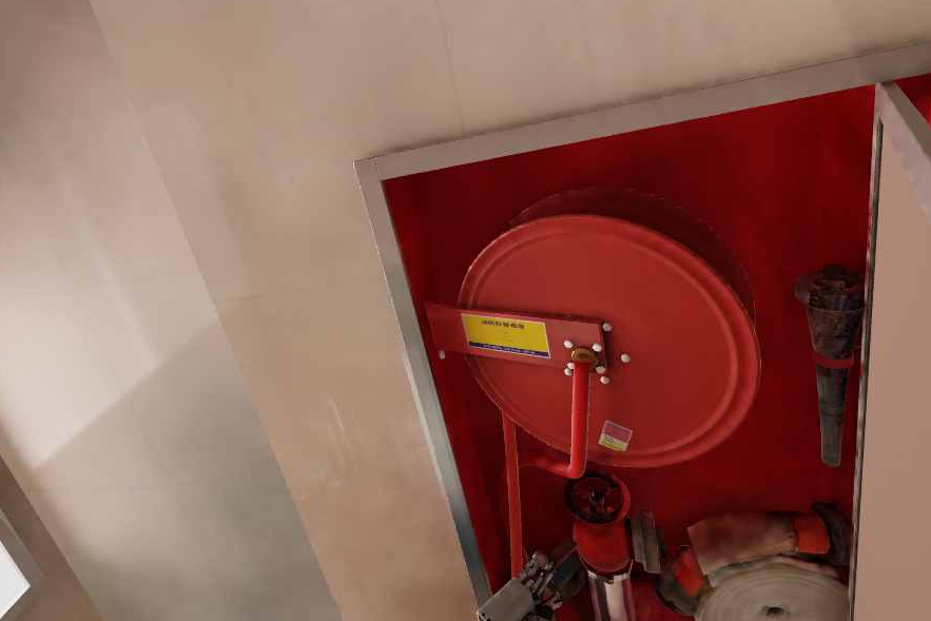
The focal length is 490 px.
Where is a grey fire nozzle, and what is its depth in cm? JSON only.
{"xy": [831, 317], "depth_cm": 69.7}
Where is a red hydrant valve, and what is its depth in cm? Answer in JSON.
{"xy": [615, 540], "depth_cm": 92.3}
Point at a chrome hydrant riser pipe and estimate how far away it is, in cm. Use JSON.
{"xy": [618, 610], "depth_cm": 98.2}
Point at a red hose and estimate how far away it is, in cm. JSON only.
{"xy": [517, 509], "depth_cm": 91.4}
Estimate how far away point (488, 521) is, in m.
1.109
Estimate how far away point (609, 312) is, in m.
0.681
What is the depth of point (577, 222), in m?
0.654
